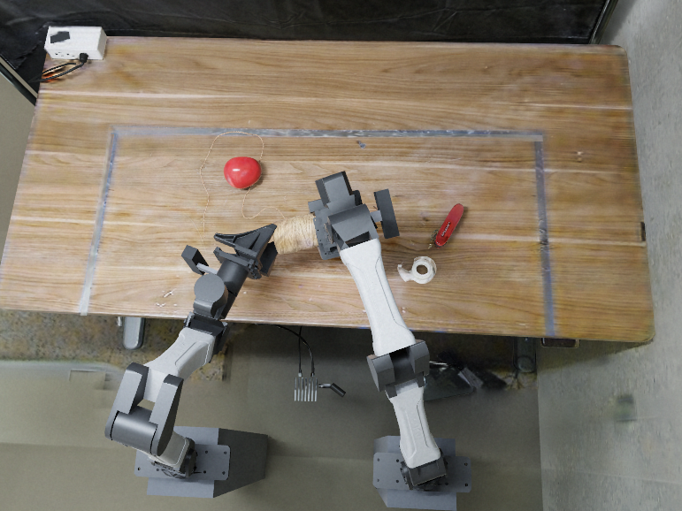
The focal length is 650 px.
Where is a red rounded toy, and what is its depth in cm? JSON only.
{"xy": [247, 171], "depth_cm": 150.0}
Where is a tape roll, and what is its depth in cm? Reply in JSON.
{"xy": [417, 277], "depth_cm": 145.1}
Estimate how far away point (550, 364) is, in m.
2.092
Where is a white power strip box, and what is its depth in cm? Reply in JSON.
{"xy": [67, 44], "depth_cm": 165.0}
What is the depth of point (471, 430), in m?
2.192
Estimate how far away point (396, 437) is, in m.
1.369
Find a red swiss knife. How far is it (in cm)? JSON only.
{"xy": [444, 229], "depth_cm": 146.9}
